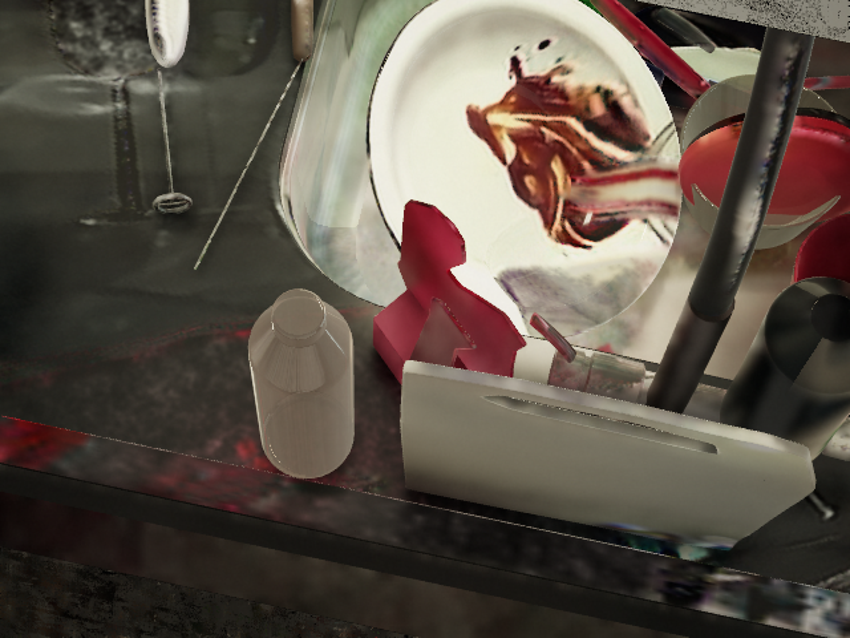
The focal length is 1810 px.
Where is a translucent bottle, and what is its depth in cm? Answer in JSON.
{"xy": [302, 387], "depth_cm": 87.1}
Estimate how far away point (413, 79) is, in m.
1.11
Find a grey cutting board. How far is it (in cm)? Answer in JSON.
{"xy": [442, 443], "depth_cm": 84.9}
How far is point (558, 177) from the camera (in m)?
1.18
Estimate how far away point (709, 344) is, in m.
0.86
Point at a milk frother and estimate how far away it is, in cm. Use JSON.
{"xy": [162, 23], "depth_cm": 107.7}
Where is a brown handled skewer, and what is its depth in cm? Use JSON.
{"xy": [303, 43], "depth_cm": 109.1}
